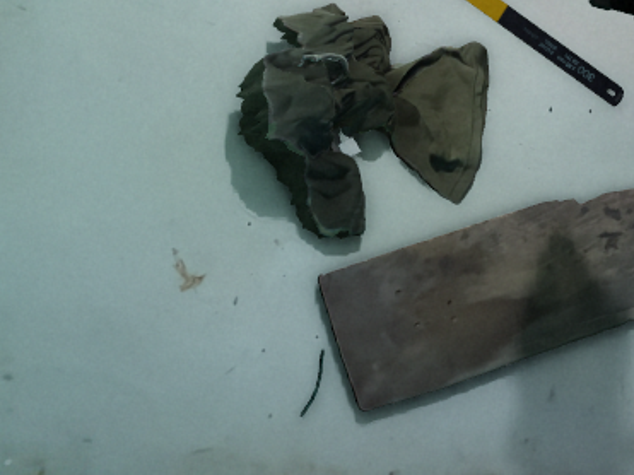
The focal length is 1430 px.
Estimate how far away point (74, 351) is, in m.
1.439
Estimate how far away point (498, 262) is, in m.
1.495
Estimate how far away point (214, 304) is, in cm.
146.3
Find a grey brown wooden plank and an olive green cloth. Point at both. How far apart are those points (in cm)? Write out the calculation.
Grey brown wooden plank: at (537, 284), depth ≈ 150.0 cm
Olive green cloth: at (351, 82), depth ≈ 144.0 cm
Gap in the image plane ≈ 28.5 cm
Depth gap = 150.0 - 144.0 = 6.0 cm
Total distance = sqrt(gap in the image plane^2 + depth gap^2) = sqrt(28.5^2 + 6.0^2) = 29.1 cm
